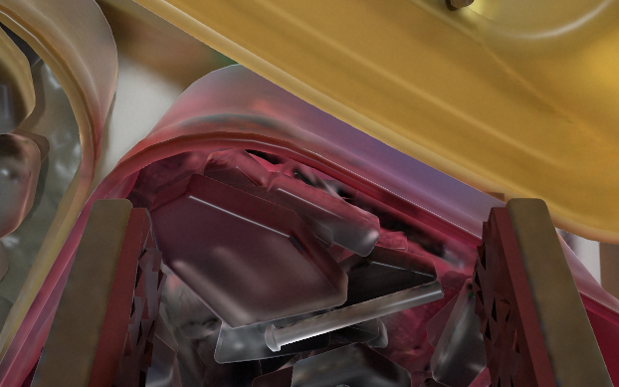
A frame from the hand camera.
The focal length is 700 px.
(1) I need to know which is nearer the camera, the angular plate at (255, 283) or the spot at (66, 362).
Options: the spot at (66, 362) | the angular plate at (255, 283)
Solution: the spot at (66, 362)
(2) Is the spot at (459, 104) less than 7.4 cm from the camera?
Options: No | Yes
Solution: No
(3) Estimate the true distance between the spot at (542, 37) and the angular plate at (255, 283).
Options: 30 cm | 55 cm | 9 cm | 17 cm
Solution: 9 cm
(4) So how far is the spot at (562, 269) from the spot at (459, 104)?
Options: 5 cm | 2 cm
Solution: 5 cm
